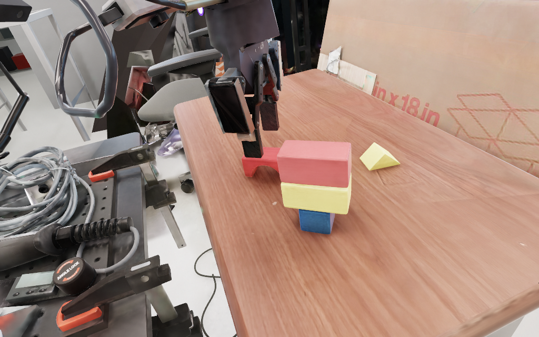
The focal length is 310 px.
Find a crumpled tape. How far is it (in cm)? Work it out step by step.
Position in the image: (333, 56)
Opposite edges: (331, 73), (335, 50)
Apparent size = √((335 - 331)² + (73 - 50)²) = 23 px
Physical size ≈ 5.0 cm
Distance = focal length × physical size / apparent size = 310 × 5.0 / 23 = 67.4 cm
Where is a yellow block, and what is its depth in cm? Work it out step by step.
Position in the image: (319, 196)
Opposite edges: (283, 202), (351, 193)
Apparent size = √((351 - 283)² + (202 - 193)²) = 69 px
Physical size ≈ 6.3 cm
Distance = focal length × physical size / apparent size = 310 × 6.3 / 69 = 28.3 cm
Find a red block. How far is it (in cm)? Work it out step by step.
Position in the image: (317, 157)
Opposite edges: (277, 162), (351, 165)
Apparent size = √((351 - 277)² + (165 - 162)²) = 74 px
Physical size ≈ 6.3 cm
Distance = focal length × physical size / apparent size = 310 × 6.3 / 74 = 26.4 cm
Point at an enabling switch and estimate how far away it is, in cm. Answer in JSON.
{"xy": [18, 250], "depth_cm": 35.2}
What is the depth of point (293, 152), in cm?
26.6
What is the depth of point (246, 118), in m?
0.294
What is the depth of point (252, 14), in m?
0.270
